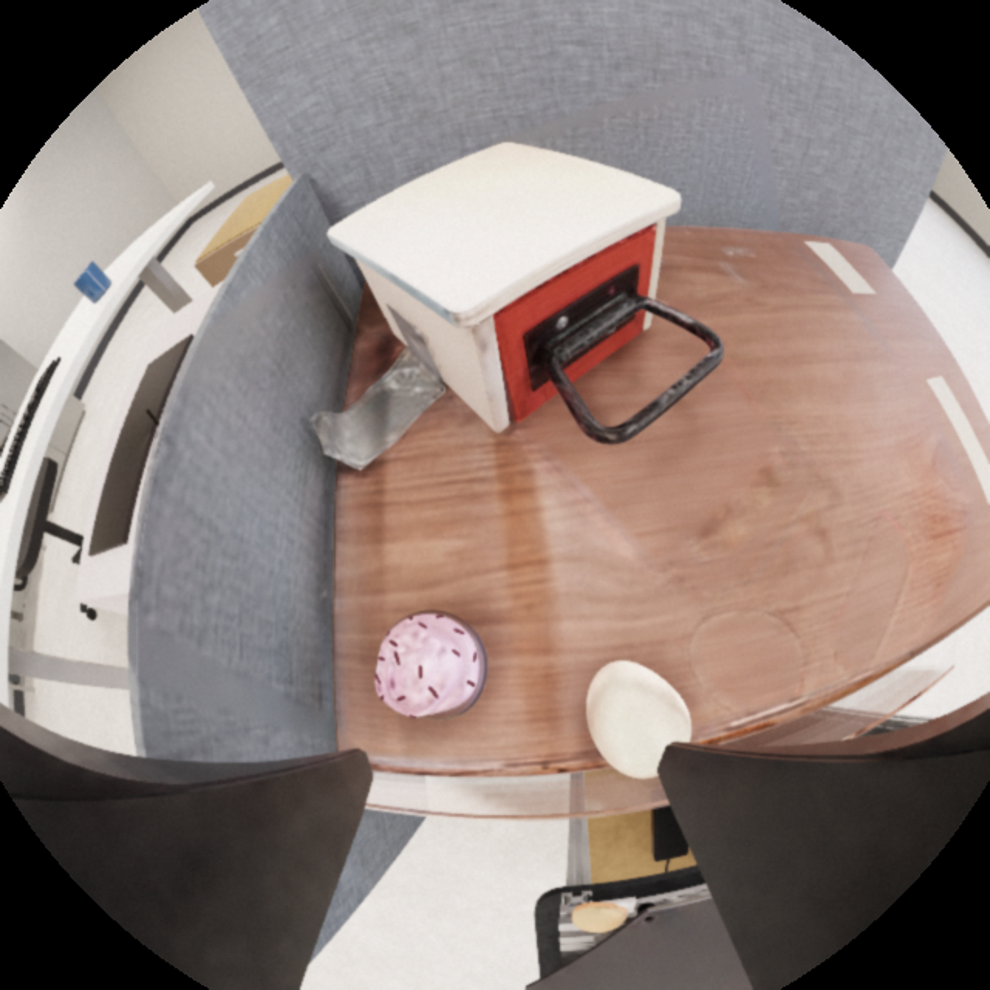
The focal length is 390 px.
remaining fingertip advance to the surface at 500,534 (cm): 13.1
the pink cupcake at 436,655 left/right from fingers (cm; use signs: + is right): -2.8
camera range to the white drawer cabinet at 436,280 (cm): 14.1
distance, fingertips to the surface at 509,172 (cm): 27.3
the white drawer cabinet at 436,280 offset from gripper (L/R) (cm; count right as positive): -2.9
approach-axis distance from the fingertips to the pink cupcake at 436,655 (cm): 6.1
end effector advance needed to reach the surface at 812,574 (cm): 8.4
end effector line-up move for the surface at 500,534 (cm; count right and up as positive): [-0.3, +1.8]
